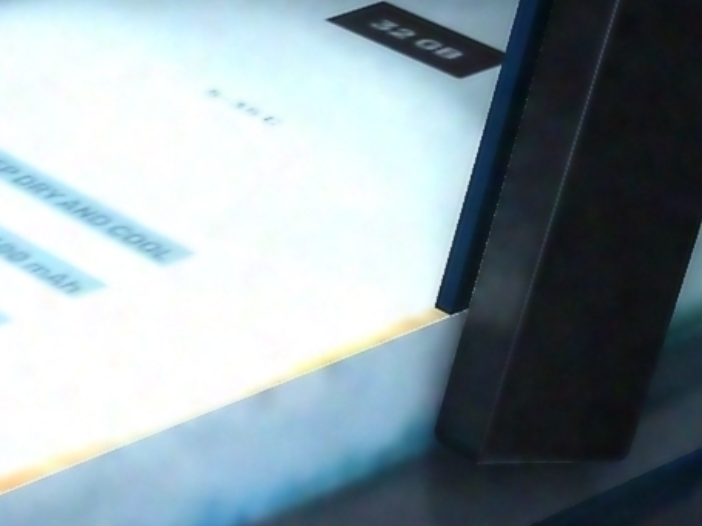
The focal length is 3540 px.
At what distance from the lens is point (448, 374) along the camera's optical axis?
29.9cm

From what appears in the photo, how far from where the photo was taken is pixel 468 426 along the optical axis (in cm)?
29.6

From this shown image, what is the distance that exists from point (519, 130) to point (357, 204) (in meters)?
0.028

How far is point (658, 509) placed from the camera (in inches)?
14.99

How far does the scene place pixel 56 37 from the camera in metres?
0.352

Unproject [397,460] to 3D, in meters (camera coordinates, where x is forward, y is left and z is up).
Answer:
(0.299, -0.004, -0.017)

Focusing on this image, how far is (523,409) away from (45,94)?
6.7cm

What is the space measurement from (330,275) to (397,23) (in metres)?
0.058

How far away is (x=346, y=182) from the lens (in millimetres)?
321

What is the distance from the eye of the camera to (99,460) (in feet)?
0.904

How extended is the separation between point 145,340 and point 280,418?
0.045ft

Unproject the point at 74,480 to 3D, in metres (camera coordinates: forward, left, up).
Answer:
(0.274, 0.021, -0.017)

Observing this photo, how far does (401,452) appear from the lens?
0.299 meters

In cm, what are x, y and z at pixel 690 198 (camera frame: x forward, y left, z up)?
(30.0, -2.9, 0.5)

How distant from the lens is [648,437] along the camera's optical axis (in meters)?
0.321

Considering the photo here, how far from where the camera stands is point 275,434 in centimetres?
28.8
